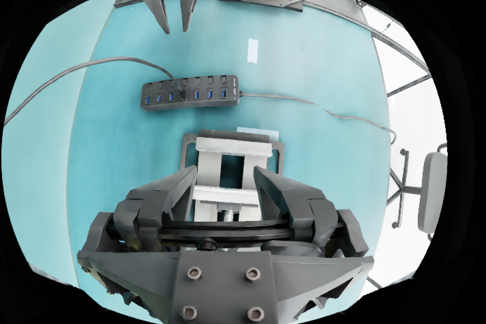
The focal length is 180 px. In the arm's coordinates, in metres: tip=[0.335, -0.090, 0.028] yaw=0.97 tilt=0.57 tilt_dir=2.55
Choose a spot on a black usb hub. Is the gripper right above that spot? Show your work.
Black usb hub: pixel (210, 94)
Spot straight below the gripper: (226, 168)
Error right in the picture ≈ -0.026 m
Error up in the picture ≈ 0.114 m
Picture right, in the arm's axes = (cos(yaw), sin(yaw)) = (cos(0.97), sin(0.97)) = (0.565, 0.825)
Picture up, in the arm's axes = (-sin(yaw), cos(yaw)) = (-0.825, 0.565)
Move = error right · picture right + error up · picture up = -0.026 · (0.565, 0.825) + 0.114 · (-0.825, 0.565) = (-0.109, 0.043) m
Target = tip + move = (0.335, -0.090) + (-0.109, 0.043) = (0.226, -0.047) m
Length of the move = √((-0.109)² + 0.043²) = 0.117 m
Lined up (within 0.02 m)? 0.117 ≥ 0.02, so no
